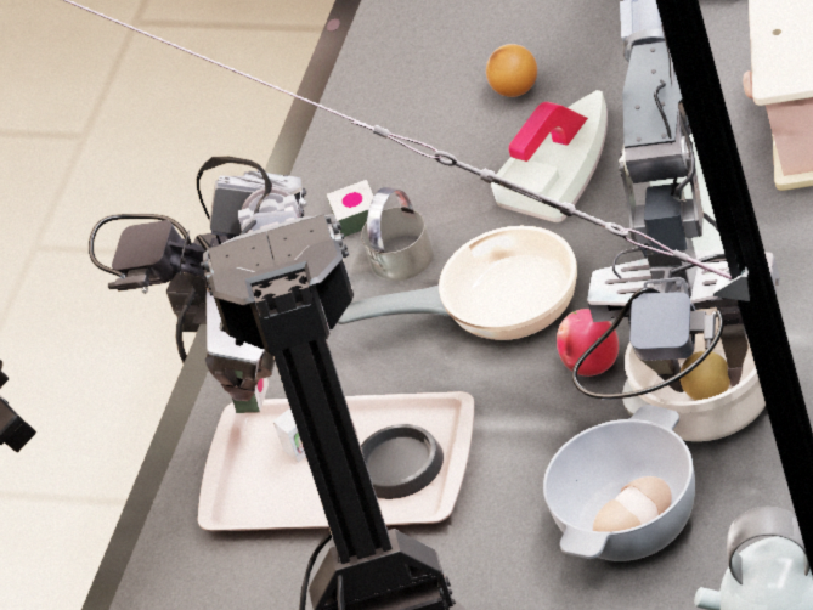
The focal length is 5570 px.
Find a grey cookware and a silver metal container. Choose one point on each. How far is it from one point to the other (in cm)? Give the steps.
Grey cookware: pixel (643, 441), depth: about 444.8 cm
Silver metal container: pixel (383, 261), depth: about 465.9 cm
Gap in the image plane: about 26.9 cm
Depth gap = 465.9 - 444.8 = 21.1 cm
Distance = sqrt(gap in the image plane^2 + depth gap^2) = sqrt(26.9^2 + 21.1^2) = 34.2 cm
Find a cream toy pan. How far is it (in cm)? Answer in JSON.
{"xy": [507, 265], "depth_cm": 465.6}
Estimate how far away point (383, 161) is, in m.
4.778
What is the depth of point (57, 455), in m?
5.700
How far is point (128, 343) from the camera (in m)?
5.793
